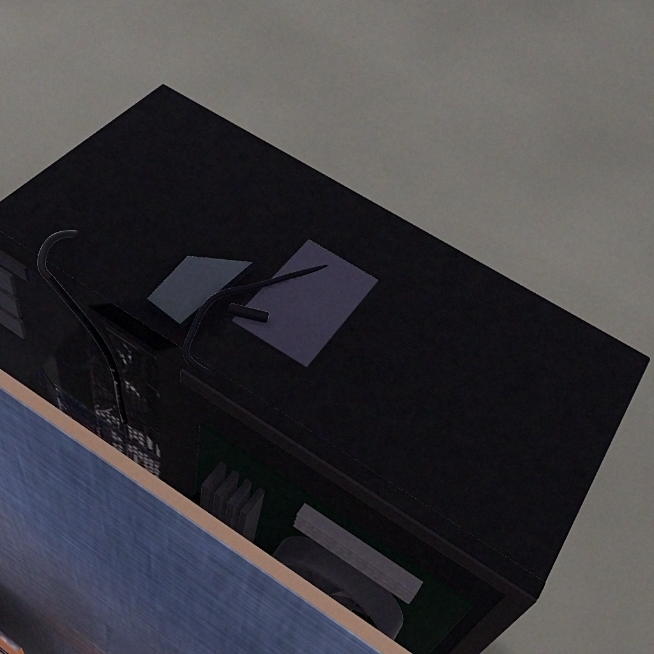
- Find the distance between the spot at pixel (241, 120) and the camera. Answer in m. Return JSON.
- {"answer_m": 1.49}
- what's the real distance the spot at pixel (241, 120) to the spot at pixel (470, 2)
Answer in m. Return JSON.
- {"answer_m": 0.68}
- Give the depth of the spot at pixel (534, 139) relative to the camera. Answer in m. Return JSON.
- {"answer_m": 1.58}
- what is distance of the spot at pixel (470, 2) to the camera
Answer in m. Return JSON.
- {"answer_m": 1.83}
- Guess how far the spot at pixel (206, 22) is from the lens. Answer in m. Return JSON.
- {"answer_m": 1.64}
